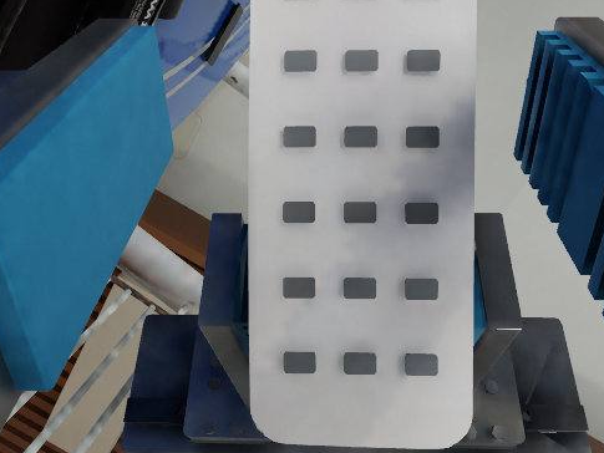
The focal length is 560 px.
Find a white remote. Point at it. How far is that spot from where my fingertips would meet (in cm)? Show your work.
Where the fingertips would meet: at (342, 92), depth ≈ 8.6 cm
White remote: at (406, 220), depth ≈ 9.2 cm
Ahead = object depth - fingertip depth = 9.2 - 8.6 = 0.6 cm
Right of the fingertips ≈ 1.1 cm
Down from the fingertips ≈ 2.0 cm
Distance = sqrt(ahead^2 + right^2 + down^2) = sqrt(0.6^2 + 1.1^2 + 2.0^2) = 2.4 cm
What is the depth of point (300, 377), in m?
0.10
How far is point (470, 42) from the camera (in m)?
0.09
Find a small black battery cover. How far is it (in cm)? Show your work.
Location: (221, 36)
Edge pixels: (207, 62), (240, 4)
Size in pixels = sqrt((240 - 207)^2 + (62 - 4)^2) = 67 px
Actual size ≈ 4.6 cm
Distance = focal length * actual size / size in pixels = 560 * 4.6 / 67 = 38.4 cm
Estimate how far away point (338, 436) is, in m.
0.10
